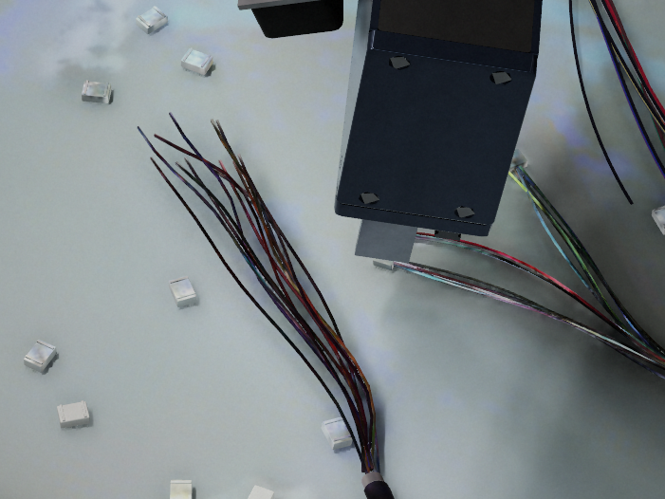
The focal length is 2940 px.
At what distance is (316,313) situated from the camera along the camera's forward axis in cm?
89.9

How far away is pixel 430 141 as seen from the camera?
29.76 inches

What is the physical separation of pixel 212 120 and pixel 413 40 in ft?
0.731

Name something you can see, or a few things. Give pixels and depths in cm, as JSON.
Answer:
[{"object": "connector housing", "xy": [46, 349], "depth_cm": 89.9}]

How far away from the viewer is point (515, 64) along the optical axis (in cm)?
72.9

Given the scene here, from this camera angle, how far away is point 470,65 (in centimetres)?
72.9

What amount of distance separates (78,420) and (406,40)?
0.208m

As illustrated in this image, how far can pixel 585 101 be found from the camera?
0.969m

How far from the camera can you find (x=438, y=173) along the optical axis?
767 mm

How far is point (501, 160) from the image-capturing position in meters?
0.760

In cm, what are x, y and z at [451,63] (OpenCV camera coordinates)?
(2.9, -4.6, 72.8)

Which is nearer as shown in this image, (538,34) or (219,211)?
(538,34)

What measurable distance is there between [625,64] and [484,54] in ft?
0.827

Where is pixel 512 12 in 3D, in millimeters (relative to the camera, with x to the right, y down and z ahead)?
(45, -59, 738)

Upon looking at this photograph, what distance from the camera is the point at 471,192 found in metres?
0.772

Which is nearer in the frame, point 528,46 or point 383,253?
point 528,46

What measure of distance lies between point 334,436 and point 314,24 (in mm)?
130
